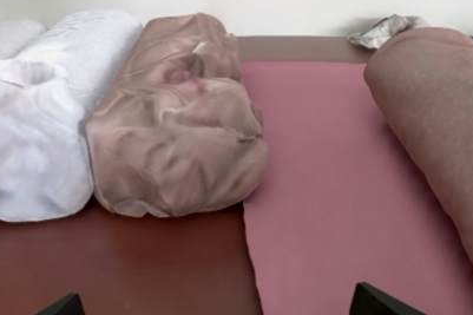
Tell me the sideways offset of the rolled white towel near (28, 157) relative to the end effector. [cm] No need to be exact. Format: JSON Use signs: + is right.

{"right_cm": -12}

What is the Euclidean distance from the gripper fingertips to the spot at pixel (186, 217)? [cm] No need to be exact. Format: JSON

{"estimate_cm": 14}

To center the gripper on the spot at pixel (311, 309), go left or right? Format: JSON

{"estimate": "right"}

